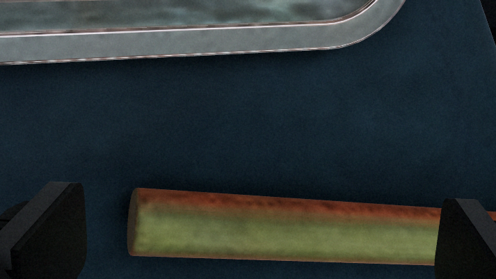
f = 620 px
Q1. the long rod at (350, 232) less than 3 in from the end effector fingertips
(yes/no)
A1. No

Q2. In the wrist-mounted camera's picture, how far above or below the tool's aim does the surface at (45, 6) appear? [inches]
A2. Offset is 1.7 in up.

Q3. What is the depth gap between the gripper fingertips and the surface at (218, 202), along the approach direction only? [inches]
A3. I'd say 3.2 in.

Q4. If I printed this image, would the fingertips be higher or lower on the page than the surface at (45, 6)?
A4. The fingertips are lower in the image.

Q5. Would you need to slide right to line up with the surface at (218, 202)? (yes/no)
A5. No

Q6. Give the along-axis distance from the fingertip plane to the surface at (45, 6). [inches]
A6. Roughly 3.1 in.

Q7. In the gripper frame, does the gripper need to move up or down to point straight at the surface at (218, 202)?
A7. Shift down.

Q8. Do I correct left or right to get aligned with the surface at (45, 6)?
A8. For the surface at (45, 6), it's left.

